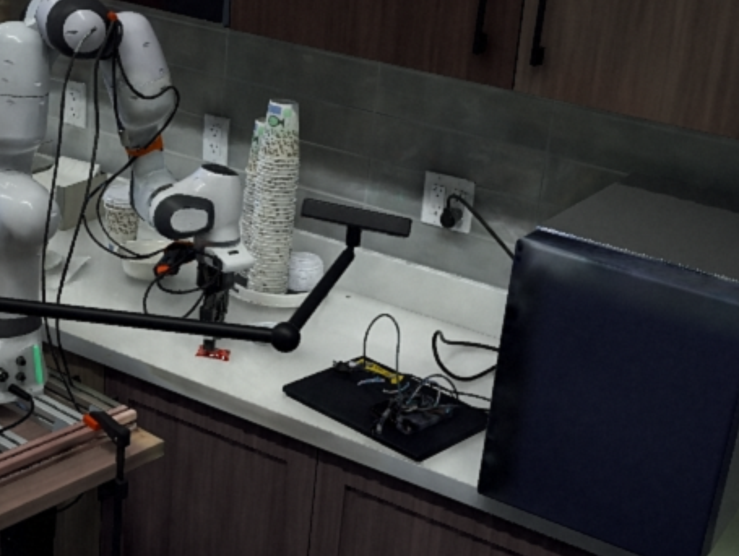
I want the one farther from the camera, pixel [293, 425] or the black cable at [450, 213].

the black cable at [450, 213]

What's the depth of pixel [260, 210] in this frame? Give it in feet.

roughly 8.5 feet

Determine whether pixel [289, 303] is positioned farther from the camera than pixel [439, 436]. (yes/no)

yes

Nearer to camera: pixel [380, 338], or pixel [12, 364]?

pixel [12, 364]

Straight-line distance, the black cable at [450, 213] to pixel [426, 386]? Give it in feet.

roughly 1.4 feet

